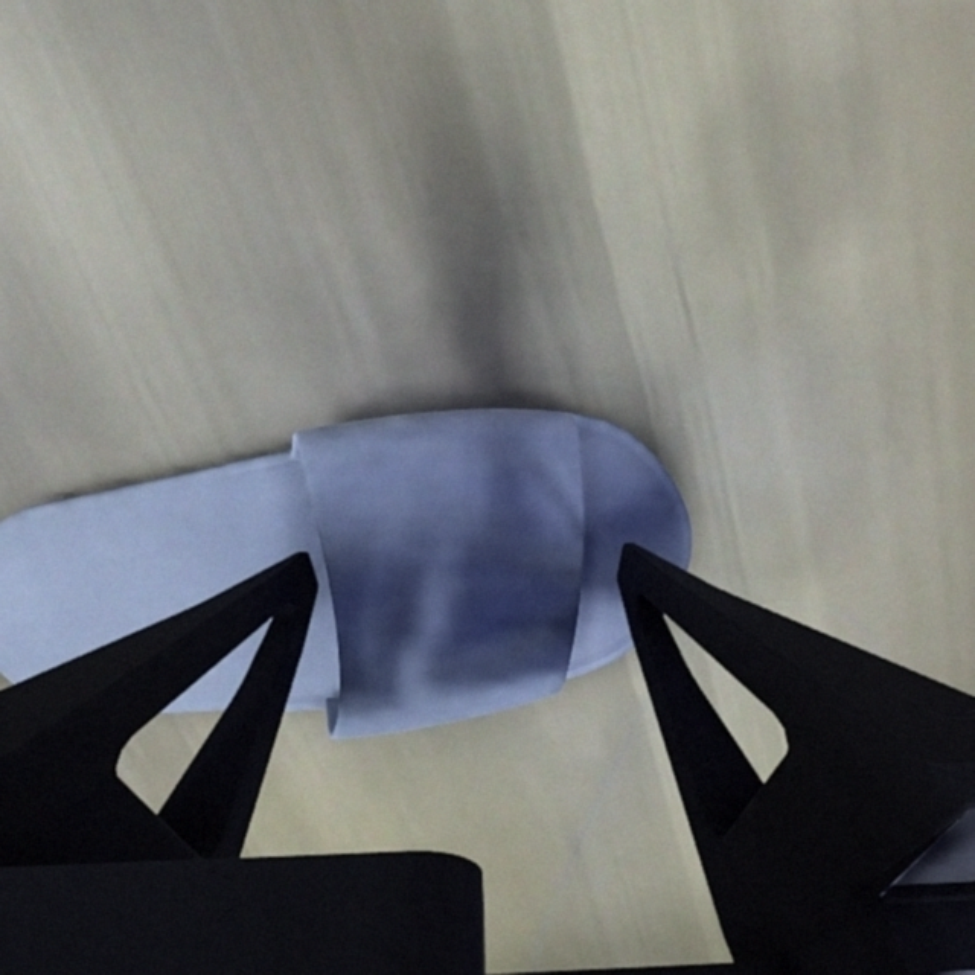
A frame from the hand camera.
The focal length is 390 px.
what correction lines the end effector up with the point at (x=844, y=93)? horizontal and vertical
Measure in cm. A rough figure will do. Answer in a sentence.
Lining the jaws up with the point at (x=844, y=93) requires a translation of 12cm to the right and 12cm up.
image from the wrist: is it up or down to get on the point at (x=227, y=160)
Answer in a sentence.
For pointing at the point at (x=227, y=160), the required shift in the wrist image is up.
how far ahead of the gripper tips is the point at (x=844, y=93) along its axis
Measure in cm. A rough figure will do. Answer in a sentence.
The point at (x=844, y=93) lies ahead of the gripper tips, along the gripper axis, by 8cm.
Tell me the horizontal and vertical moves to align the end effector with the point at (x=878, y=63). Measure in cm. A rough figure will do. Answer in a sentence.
Aiming the tool tip at the point at (x=878, y=63) without moving forward requires 13cm to the right and 13cm up.
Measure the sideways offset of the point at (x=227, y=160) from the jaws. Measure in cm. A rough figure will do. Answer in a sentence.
The left/right gap between the gripper fingers and the point at (x=227, y=160) measures 8cm to the left.
